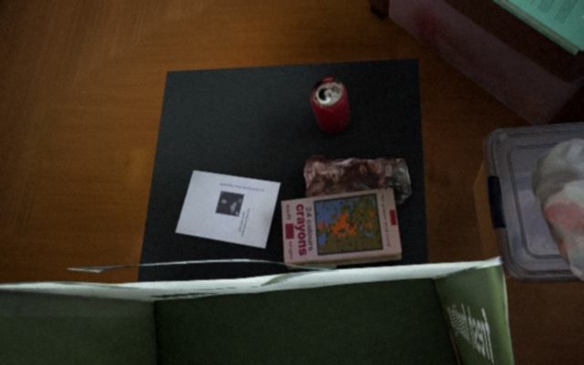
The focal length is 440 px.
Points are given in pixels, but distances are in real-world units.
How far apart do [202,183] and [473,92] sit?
92.2 cm

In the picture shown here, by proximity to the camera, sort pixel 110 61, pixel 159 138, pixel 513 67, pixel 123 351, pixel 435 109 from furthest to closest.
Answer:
1. pixel 110 61
2. pixel 435 109
3. pixel 513 67
4. pixel 159 138
5. pixel 123 351

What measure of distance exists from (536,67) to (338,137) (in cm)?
55.8

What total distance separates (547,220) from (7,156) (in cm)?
165.6

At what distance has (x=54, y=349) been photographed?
52.3 centimetres

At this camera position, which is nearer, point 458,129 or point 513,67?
point 513,67

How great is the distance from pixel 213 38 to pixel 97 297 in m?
1.14

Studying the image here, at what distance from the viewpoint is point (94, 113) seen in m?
1.55

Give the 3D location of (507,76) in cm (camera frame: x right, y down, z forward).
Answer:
(57.0, -28.1, 116.3)

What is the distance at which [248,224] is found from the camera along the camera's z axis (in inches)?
33.46

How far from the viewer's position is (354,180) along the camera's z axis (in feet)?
2.60

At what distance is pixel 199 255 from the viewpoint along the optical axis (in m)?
0.85

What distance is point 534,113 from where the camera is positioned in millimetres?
1190

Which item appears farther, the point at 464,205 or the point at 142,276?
the point at 464,205

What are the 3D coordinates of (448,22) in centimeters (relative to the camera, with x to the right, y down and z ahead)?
(42.4, -43.4, 119.5)

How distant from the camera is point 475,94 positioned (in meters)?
1.36

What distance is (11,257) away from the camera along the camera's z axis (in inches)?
55.76

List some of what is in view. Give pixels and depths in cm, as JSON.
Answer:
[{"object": "red soda can", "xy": [328, 101], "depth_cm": 77.1}, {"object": "crayon box", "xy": [354, 230], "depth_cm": 77.0}, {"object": "white paper sheet", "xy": [243, 210], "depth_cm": 86.1}, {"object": "snack package", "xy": [392, 170], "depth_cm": 78.5}]
